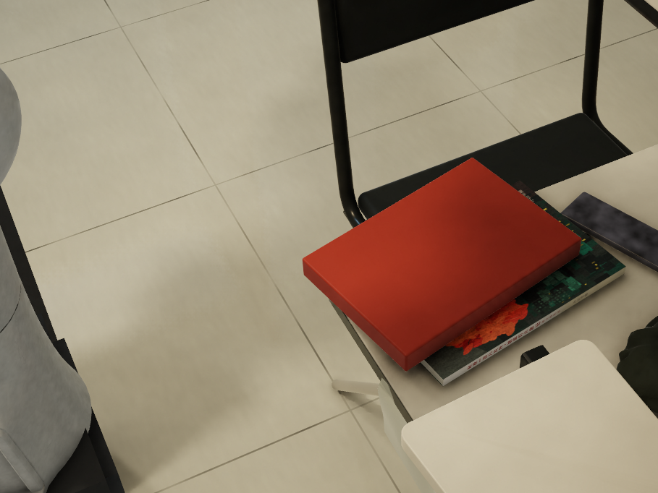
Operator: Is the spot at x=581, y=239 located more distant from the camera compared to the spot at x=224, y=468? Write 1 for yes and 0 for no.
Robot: 0
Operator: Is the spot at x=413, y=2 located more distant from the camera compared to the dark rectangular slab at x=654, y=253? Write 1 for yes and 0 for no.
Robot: 1
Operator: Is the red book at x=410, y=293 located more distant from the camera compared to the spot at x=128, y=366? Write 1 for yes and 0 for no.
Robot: 0
